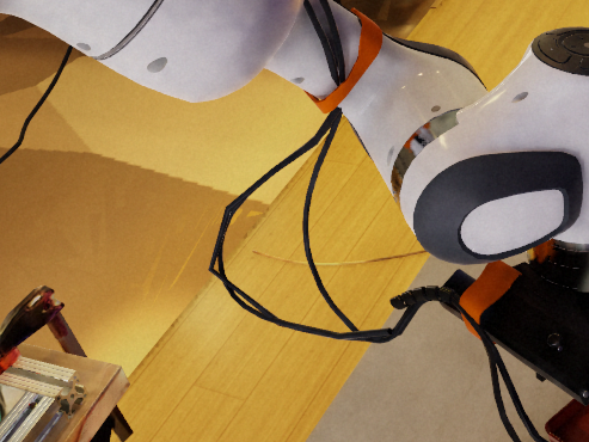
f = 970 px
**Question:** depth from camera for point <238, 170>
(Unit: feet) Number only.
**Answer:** 8.7

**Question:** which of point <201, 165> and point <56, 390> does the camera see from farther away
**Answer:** point <201, 165>

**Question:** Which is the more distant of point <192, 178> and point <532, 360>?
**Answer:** point <192, 178>

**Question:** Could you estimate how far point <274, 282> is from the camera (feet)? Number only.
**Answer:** 7.5

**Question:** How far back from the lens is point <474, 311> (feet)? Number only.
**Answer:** 2.2

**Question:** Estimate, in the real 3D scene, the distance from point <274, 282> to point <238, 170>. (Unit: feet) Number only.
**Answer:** 1.6

